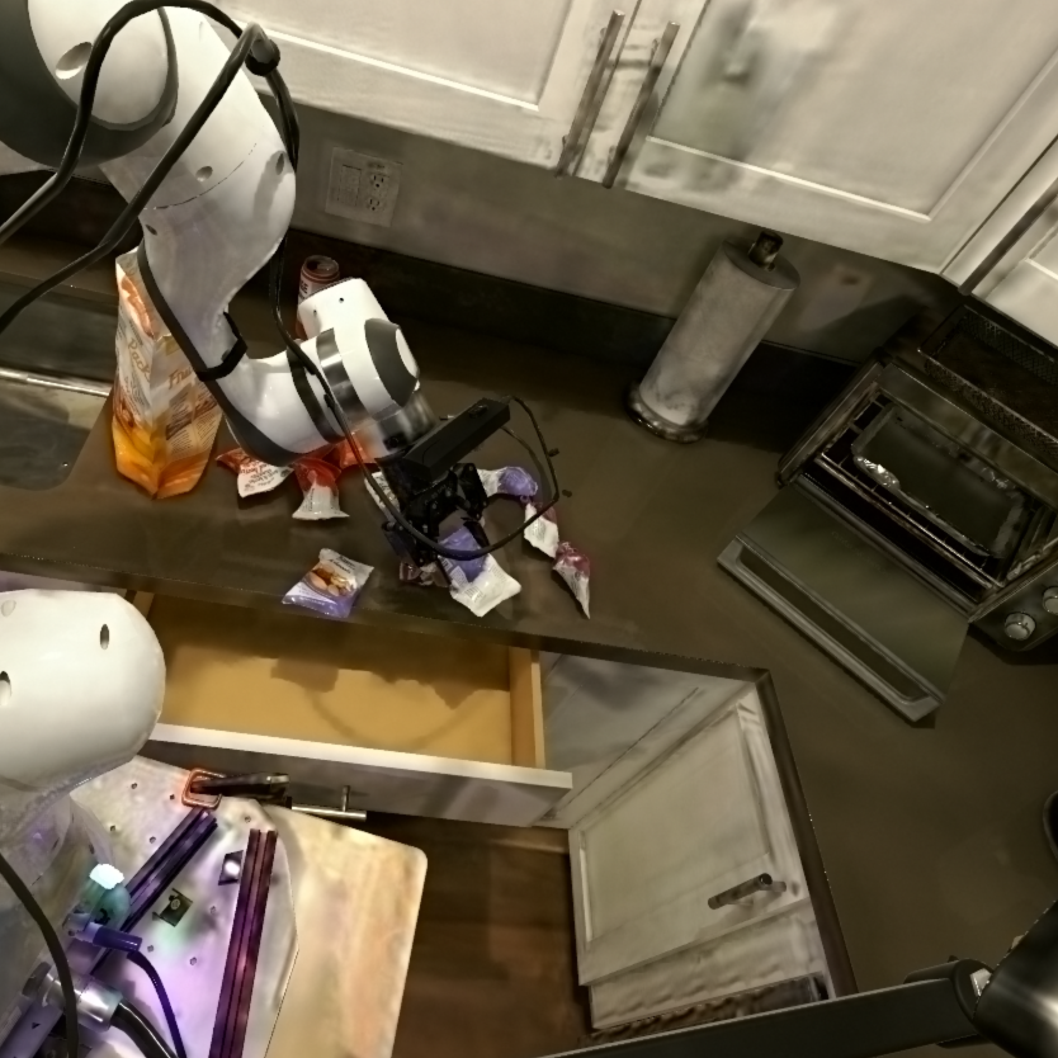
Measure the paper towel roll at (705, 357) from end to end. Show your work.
True size: about 29.1 cm
Opposite edges: (667, 423), (759, 266)
Apparent size = sqrt((759 - 667)^2 + (423 - 266)^2) = 182 px
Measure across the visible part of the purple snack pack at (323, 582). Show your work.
True size: about 6.5 cm
Opposite edges: (307, 573), (354, 599)
Apparent size = sqrt((354 - 307)^2 + (599 - 573)^2) = 54 px
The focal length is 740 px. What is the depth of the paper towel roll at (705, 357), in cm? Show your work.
Depth = focal length * true size / apparent size = 740 * 29.1 / 182 = 118.3 cm
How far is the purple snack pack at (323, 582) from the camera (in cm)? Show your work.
Depth = focal length * true size / apparent size = 740 * 6.5 / 54 = 89.1 cm
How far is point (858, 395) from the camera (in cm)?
110.9
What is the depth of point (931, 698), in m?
0.974
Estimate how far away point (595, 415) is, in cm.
127.1
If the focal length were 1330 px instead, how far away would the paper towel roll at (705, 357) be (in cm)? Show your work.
Depth = focal length * true size / apparent size = 1330 * 29.1 / 182 = 212.7 cm
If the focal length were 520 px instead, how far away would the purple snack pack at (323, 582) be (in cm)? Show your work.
Depth = focal length * true size / apparent size = 520 * 6.5 / 54 = 62.6 cm
